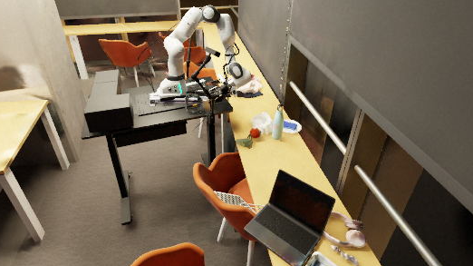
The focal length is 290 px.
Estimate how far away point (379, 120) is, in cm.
122.6
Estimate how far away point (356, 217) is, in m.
1.770
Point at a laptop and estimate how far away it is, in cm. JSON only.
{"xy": [294, 210], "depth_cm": 142.5}
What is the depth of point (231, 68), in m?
1.921
